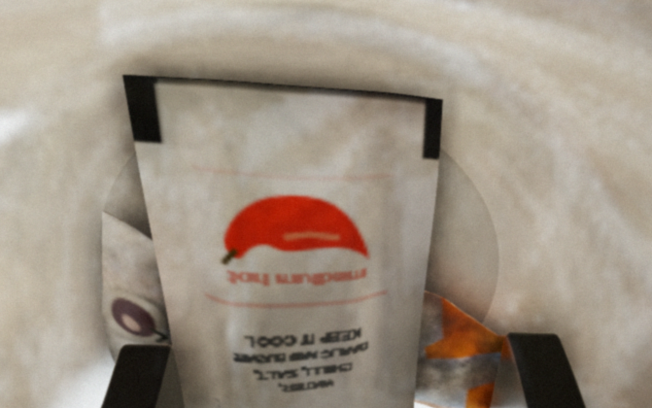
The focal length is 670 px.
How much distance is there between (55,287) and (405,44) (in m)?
0.07

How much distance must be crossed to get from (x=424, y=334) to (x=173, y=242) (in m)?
0.04

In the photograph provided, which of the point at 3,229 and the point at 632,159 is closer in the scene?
the point at 632,159

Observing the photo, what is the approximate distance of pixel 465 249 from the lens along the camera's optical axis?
0.10 meters

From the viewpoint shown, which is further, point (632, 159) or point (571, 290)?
point (571, 290)

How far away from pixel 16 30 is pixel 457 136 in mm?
56

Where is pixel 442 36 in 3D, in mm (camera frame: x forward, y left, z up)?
(72, -13, 18)

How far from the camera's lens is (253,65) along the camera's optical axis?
0.09 meters

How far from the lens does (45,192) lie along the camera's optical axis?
99 mm

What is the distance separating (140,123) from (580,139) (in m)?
0.05

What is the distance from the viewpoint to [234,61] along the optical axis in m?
0.09

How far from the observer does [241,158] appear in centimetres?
8.4

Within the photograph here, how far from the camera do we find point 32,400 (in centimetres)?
11.3

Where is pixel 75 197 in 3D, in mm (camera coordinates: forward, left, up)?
(101, 38, 1)

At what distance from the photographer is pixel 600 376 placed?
4.00 inches

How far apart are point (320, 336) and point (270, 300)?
0.033ft

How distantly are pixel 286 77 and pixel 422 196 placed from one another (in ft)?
0.08

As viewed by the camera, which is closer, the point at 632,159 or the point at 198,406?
the point at 632,159

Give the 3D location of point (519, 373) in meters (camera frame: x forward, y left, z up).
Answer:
(0.089, -0.026, -0.023)

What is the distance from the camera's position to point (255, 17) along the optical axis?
0.08 m

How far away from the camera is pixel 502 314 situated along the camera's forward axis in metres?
0.11
